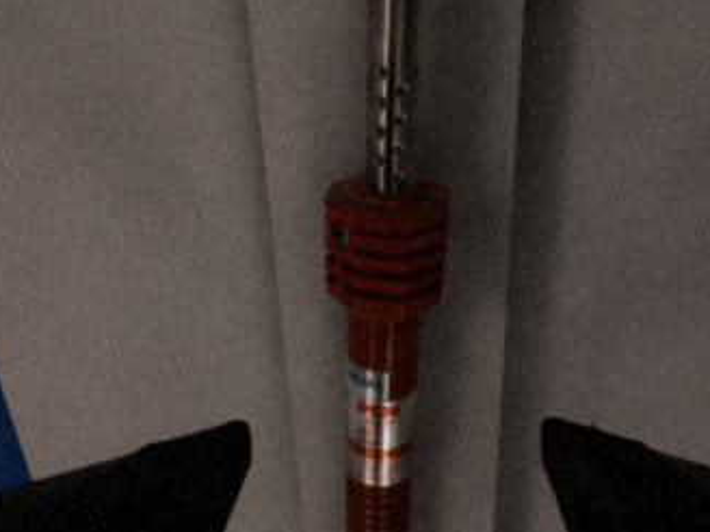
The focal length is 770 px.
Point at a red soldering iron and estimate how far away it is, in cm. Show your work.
Location: (375, 284)
Endpoints: (324, 198), (449, 210)
Span in pixels = sqrt((449 - 324)**2 + (210 - 198)**2) = 126 px
Physical span ~ 2.5 cm
Distance = focal length * physical span / span in pixels = 770 * 2.5 / 126 = 15.3 cm
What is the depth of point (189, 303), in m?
0.200
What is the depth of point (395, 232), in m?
0.149
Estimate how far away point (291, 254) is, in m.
0.176
